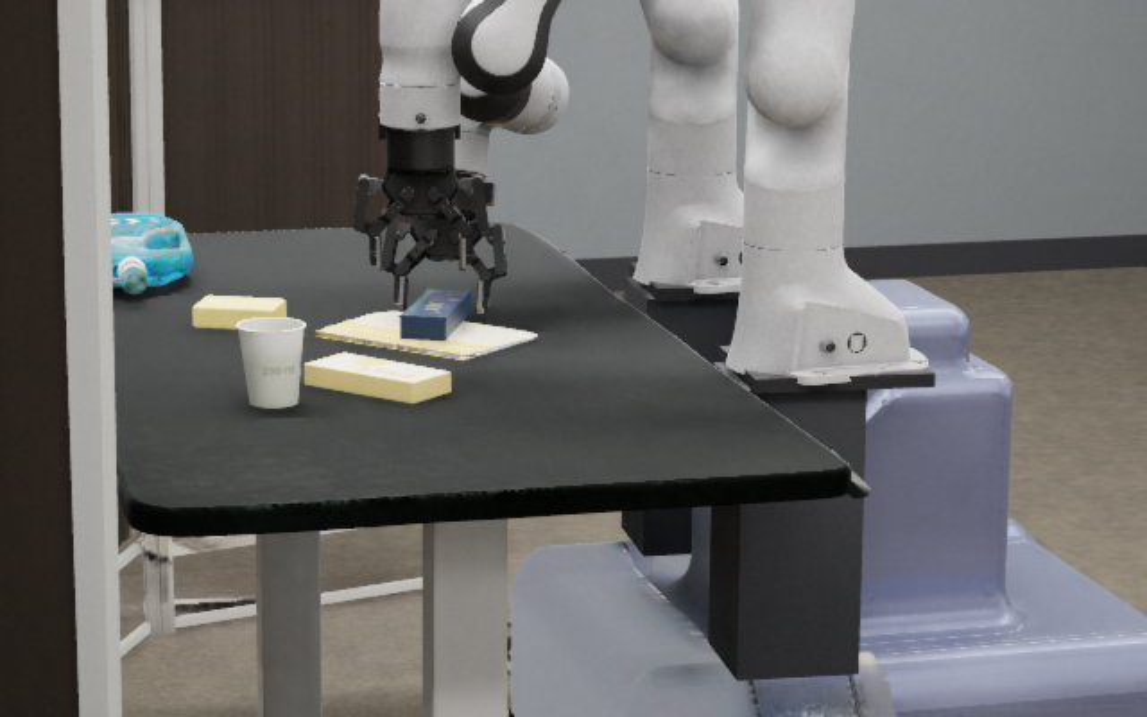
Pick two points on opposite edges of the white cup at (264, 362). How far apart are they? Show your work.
True size ≈ 6.0 cm
Edges: (243, 362), (300, 362)
Apparent size = 300 − 243 = 57 px
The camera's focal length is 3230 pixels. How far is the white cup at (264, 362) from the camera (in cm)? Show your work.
Depth = focal length × true size ÷ apparent size = 3230 × 6.0 ÷ 57 = 340.0 cm
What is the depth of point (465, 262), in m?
3.551
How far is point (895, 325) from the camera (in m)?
3.557
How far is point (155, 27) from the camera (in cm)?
483.5
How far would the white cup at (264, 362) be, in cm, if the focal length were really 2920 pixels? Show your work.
Depth = focal length × true size ÷ apparent size = 2920 × 6.0 ÷ 57 = 307.4 cm
